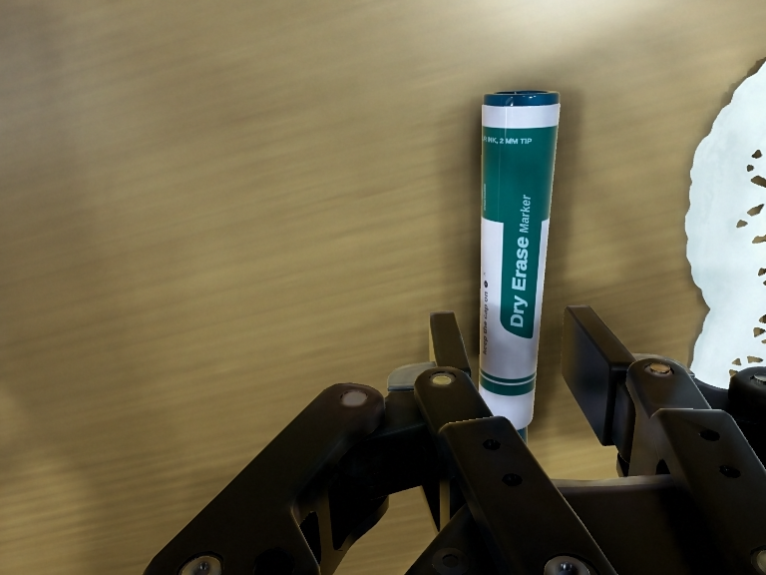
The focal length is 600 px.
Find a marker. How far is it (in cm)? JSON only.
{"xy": [519, 227], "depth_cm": 15.4}
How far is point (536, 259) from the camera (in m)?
0.159
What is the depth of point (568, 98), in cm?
16.1
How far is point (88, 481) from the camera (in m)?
0.208
